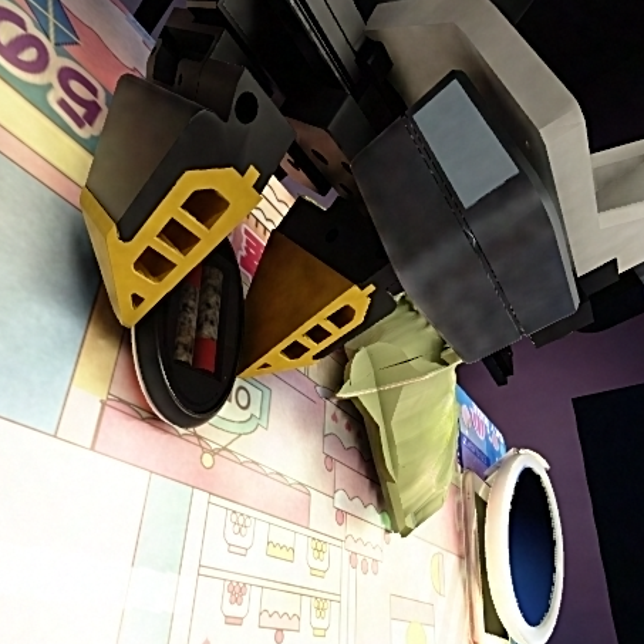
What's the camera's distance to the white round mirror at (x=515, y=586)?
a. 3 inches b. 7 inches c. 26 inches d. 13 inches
d. 13 inches
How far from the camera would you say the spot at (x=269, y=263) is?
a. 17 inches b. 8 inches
b. 8 inches
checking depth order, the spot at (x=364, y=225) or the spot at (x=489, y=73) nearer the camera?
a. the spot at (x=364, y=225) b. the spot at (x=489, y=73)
b. the spot at (x=489, y=73)
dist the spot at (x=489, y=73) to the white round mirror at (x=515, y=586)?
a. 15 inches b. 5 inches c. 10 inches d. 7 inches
a. 15 inches
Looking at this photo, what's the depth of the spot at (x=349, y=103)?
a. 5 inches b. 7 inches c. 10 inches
a. 5 inches
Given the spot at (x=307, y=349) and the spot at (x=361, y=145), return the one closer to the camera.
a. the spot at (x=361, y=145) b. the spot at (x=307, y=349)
a. the spot at (x=361, y=145)
